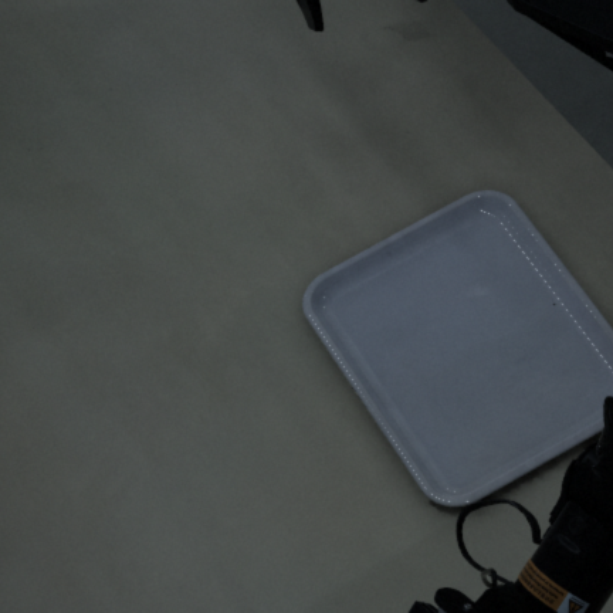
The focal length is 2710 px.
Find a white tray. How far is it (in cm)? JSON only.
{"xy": [514, 322], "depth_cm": 215.8}
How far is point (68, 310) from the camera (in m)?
2.237
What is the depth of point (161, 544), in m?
2.090
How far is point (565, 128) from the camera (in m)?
2.270
